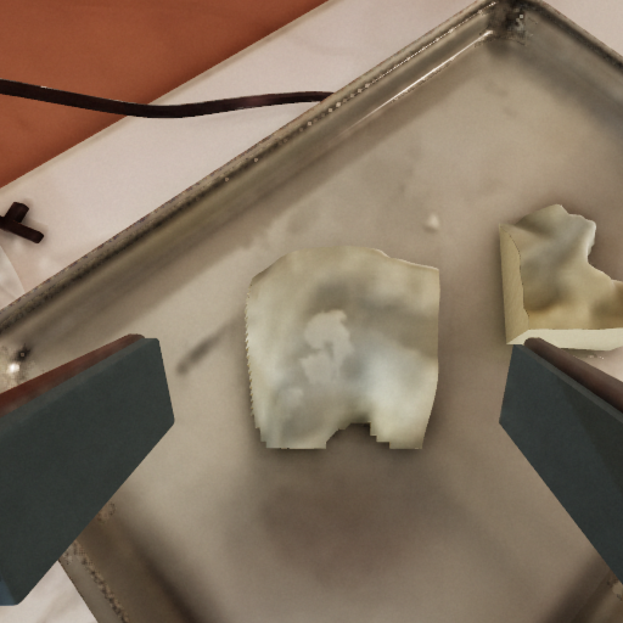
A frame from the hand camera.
Looking at this frame, how far are the fingertips from the surface at x=600, y=593?
(1) 0.093m (2) 0.130m
=> (2)
Left of the end effector or right of it, where's the surface at x=130, y=71?
(1) left (2) right
=> (1)
How far should the hand move laterally to line up with the surface at x=183, y=450?
(1) 0.061m to the left (2) 0.061m to the right
=> (1)
How far forward is the surface at x=183, y=450, measured from the fingertips along where the gripper points?
(1) 0.069m (2) 0.039m
=> (2)
Compute the distance along the gripper's forward axis from the finger tips to the surface at x=130, y=71.
(1) 1.113m (2) 0.308m (3) 0.586m
=> (2)
